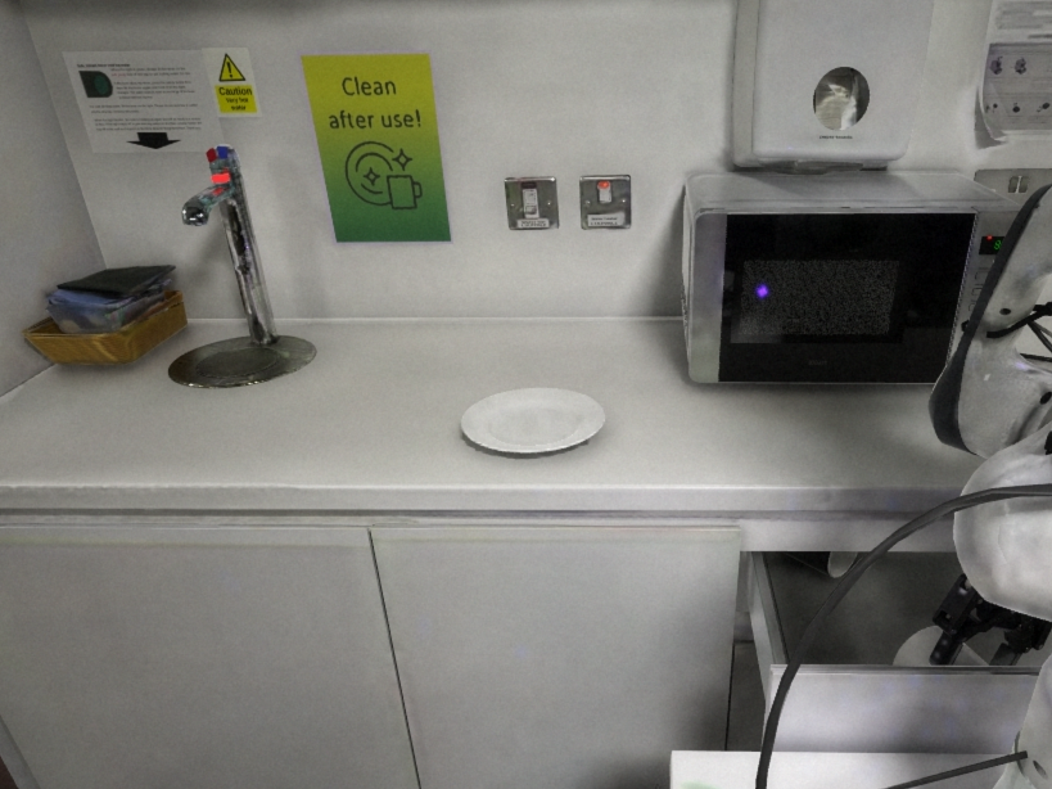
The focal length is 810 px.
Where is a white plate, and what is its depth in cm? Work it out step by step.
Location: (554, 414)
Endpoints: (461, 420), (604, 420)
Span in the image = 604 - 461 = 143 px
Physical span ≈ 18.8 cm
Depth = focal length * physical span / span in the image = 810 * 18.8 / 143 = 106.5 cm
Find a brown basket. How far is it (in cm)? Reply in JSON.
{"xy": [87, 347], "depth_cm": 121.9}
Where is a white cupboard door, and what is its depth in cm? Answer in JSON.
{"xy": [239, 652], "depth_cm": 109.1}
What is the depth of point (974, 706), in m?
0.77
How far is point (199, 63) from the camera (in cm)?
126.3
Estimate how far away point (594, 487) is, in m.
0.94
